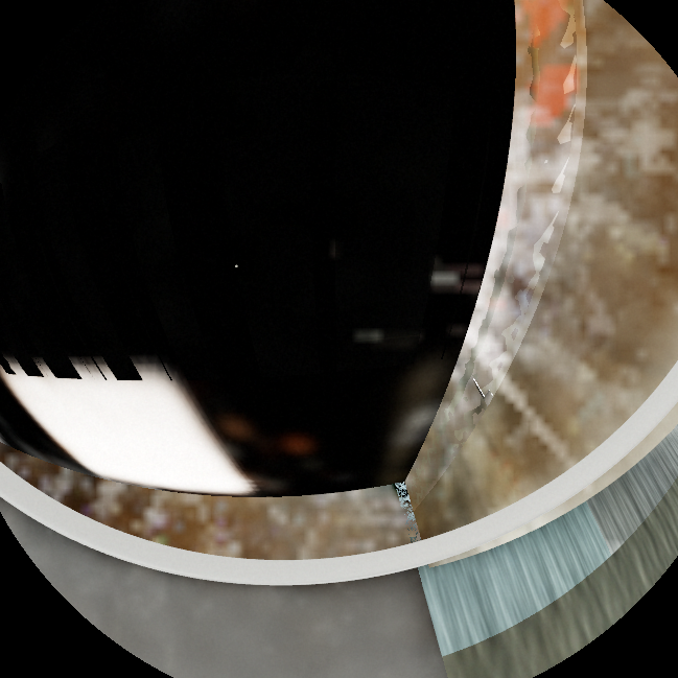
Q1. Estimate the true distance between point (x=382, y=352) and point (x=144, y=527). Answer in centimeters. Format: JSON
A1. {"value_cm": 139.7}

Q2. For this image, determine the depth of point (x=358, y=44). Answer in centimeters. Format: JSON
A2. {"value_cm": 22.4}

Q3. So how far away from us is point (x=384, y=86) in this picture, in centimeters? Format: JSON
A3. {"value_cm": 27.1}

